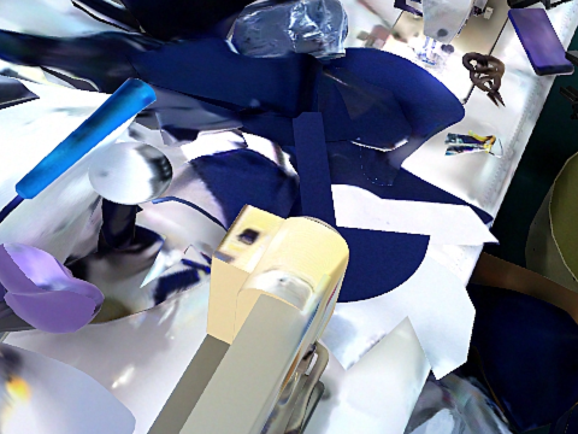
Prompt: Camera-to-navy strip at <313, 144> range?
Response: 5.4 feet

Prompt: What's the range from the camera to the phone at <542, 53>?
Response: 6.1 feet

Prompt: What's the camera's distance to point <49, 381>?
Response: 4.2 feet

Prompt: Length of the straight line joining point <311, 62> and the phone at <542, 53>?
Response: 1.5 feet

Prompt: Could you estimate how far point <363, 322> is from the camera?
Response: 4.8 feet

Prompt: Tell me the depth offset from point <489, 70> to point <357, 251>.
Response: -0.9 feet

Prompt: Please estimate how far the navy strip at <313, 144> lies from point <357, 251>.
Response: 0.7 feet

